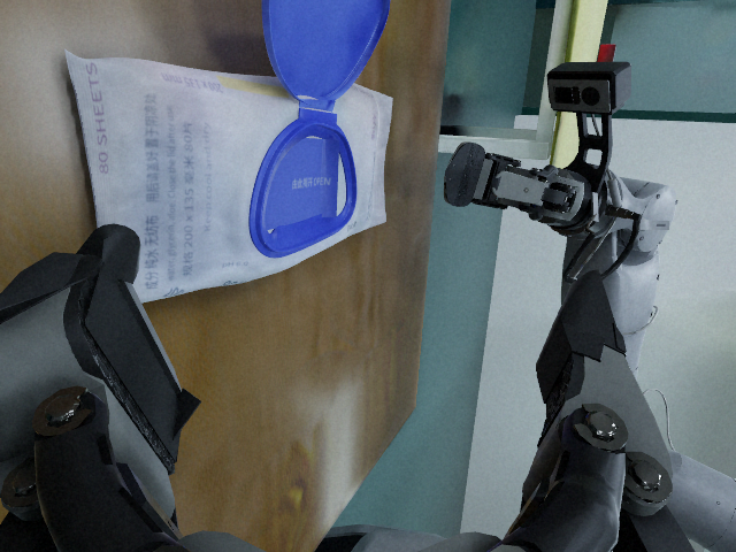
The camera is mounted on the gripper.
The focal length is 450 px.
how much left or right till im lined up with the surface at <161, 175>
Left: 0.085 m
In the approach direction, what's the distance between the fingertips and the white wet wipes pack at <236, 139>?
Approximately 0.096 m
How far in front of the tool tip does the surface at <161, 175> sit along the tool axis, ignoring sideways offset?
Approximately 0.070 m
How far are the gripper fingertips from the surface at <178, 152>?
Approximately 0.109 m
